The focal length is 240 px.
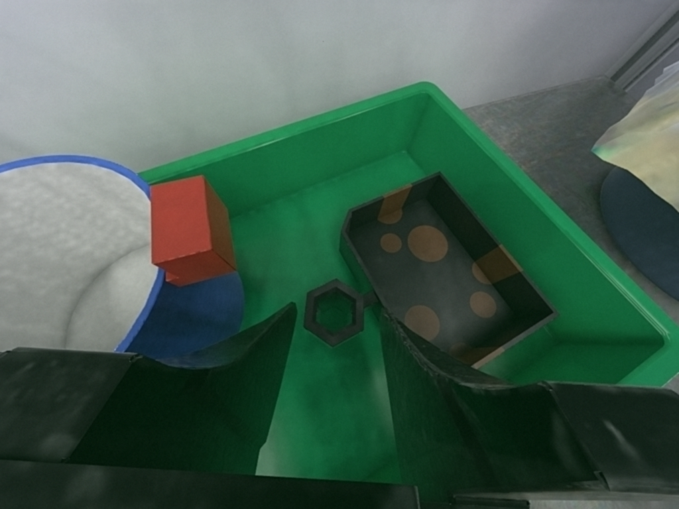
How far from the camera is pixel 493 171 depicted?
0.566ft

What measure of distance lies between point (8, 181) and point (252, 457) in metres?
0.151

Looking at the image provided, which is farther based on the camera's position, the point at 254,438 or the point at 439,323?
the point at 439,323

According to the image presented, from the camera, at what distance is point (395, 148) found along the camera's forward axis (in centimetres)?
23.6

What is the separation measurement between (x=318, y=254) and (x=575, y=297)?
179 millimetres

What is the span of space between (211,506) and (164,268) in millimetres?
68

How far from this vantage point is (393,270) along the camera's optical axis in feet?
0.628

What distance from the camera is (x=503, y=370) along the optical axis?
6.65 inches

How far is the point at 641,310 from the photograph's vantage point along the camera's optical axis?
5.10 inches

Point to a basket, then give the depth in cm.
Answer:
(440, 251), 19.9 cm

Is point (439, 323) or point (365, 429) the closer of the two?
point (365, 429)

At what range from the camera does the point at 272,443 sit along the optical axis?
0.487 feet

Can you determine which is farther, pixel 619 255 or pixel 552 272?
pixel 619 255

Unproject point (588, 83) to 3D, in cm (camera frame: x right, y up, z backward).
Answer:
(31.8, 21.8, -30.5)

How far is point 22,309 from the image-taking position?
4.85 inches

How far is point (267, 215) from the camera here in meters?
0.212

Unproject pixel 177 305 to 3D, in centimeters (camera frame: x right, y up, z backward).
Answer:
(-6.0, -1.9, -8.9)

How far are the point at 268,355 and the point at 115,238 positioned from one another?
132 millimetres
